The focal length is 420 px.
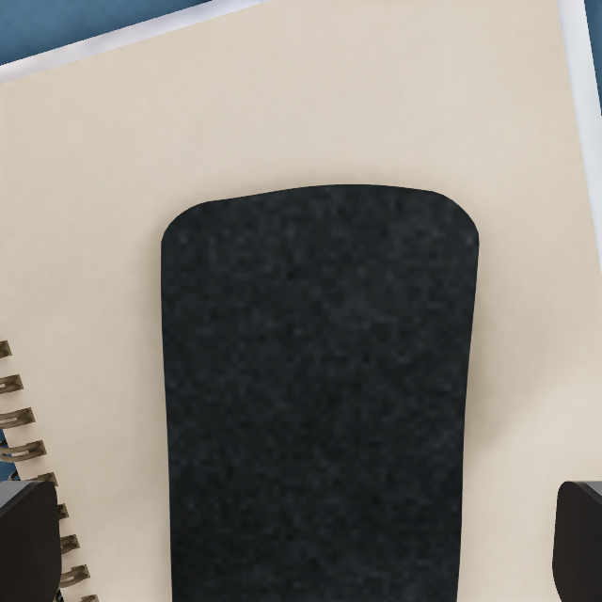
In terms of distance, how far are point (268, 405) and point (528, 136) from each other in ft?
0.262

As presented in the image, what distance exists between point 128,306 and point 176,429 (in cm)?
3.6

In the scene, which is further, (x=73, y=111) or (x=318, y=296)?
(x=73, y=111)

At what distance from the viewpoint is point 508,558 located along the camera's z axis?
10.5cm

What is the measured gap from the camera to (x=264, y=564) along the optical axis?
79 millimetres

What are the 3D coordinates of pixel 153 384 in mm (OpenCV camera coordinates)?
(-35, 20, 100)

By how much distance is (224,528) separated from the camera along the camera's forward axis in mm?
78

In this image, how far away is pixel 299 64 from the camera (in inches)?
3.59

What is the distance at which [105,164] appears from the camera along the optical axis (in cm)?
9.4

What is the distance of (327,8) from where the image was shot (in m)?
0.090

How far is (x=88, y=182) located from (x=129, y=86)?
23 millimetres

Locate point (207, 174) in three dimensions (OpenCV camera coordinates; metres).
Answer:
(-0.021, -0.028, 0.094)

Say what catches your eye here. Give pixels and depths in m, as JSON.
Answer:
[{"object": "black whiteboard eraser", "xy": [311, 425], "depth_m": 0.075}]

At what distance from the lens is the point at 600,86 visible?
100 millimetres

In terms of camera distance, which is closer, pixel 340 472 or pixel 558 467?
pixel 340 472

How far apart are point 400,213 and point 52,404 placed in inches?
3.56

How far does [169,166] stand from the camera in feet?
0.308
